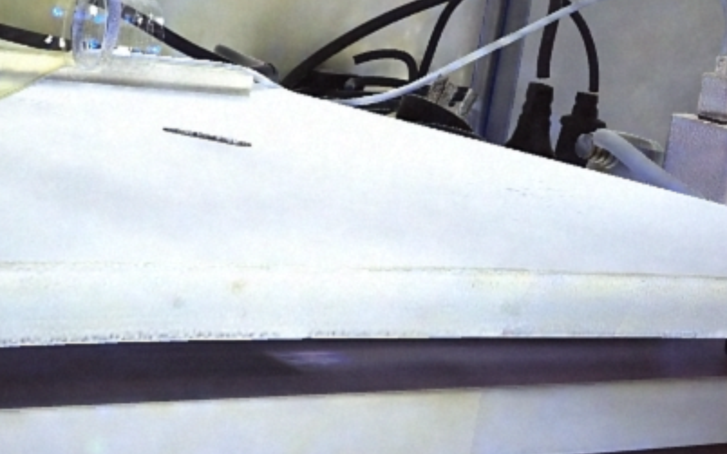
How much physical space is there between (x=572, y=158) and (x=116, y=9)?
376 mm

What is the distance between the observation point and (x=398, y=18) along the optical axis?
1.029m

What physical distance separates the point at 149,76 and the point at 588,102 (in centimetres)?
28.1

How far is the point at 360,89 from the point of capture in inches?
39.95

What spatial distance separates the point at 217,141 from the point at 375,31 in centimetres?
42.4

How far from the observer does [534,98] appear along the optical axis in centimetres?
91.3

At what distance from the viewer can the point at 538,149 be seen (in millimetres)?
914

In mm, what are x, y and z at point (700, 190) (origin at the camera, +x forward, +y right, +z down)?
(867, 143, -15)

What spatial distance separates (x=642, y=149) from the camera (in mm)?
881

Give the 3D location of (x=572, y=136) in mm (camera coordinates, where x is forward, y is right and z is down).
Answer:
(961, 99, -43)

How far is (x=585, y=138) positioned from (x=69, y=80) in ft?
0.819

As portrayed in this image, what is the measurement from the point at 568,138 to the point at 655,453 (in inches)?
16.29

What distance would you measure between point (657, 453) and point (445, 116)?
350 mm

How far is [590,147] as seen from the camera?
87.2 cm

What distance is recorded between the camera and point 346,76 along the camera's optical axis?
100.7cm

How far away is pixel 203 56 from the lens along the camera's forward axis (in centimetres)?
87.8

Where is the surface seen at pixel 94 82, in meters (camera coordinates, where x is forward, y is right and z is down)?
(0.735, -0.098, -0.053)

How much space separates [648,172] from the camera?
0.821m
